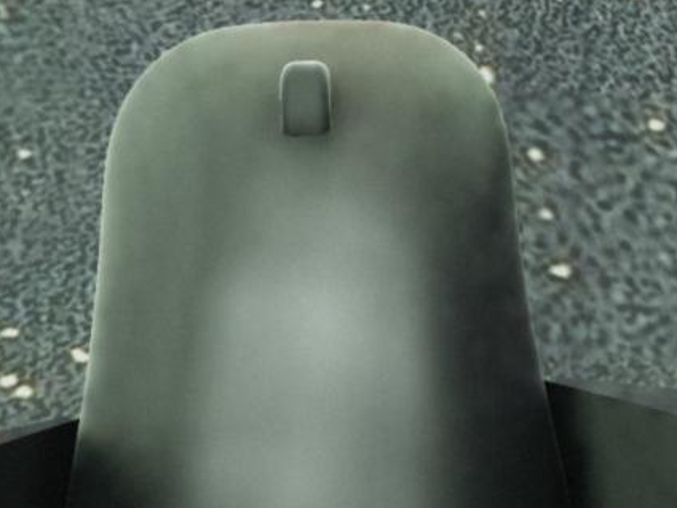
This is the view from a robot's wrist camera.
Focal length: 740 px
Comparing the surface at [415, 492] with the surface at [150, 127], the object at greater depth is the surface at [150, 127].
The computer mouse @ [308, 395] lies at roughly 0.09 m from the camera.
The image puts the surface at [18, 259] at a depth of 0.28 m.
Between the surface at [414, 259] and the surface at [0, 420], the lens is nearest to the surface at [414, 259].
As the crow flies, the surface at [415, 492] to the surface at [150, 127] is 0.07 m.
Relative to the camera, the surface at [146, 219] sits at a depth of 0.10 m.
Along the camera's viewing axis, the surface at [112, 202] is 0.11 m out.
